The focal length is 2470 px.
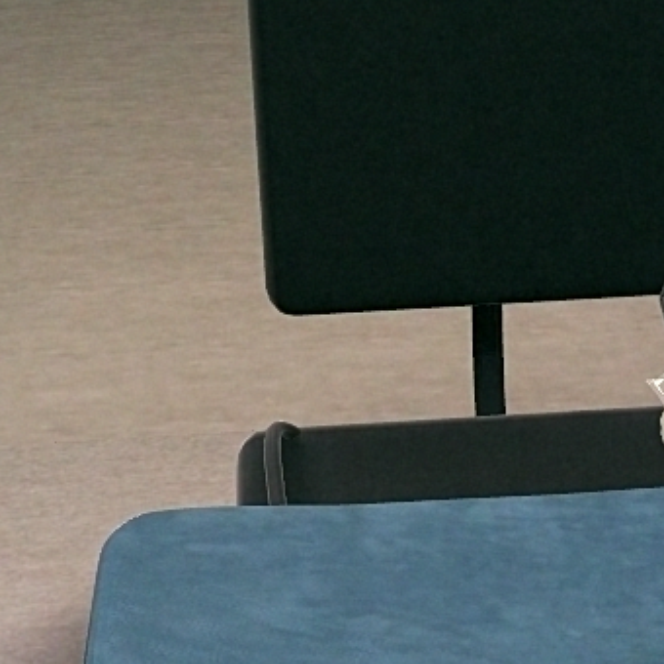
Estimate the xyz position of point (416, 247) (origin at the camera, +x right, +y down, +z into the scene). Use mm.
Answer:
(81, -81, 2360)

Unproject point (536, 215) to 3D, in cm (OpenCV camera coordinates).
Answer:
(19.4, -11.1, 235.1)

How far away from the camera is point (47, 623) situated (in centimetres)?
297.9

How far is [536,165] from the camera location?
2.329 meters

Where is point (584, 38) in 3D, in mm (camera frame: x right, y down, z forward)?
(233, -270, 2277)

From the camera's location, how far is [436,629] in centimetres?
153.1

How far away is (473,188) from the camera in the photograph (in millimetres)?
2337

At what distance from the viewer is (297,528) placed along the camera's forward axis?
165.3cm

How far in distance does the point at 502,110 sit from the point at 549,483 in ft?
1.148

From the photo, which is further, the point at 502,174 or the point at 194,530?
the point at 502,174

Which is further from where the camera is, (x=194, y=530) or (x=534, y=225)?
(x=534, y=225)

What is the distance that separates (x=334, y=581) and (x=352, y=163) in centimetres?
79.8

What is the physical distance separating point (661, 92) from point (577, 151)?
3.75 inches

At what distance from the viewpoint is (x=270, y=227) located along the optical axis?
2.355 metres

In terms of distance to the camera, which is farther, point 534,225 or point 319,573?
point 534,225

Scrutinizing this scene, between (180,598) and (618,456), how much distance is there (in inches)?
33.22

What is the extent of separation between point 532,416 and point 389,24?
0.420 metres

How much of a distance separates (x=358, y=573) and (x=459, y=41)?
0.804 m

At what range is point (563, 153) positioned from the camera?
232.5cm

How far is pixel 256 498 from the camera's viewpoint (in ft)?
7.543

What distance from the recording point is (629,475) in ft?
7.549
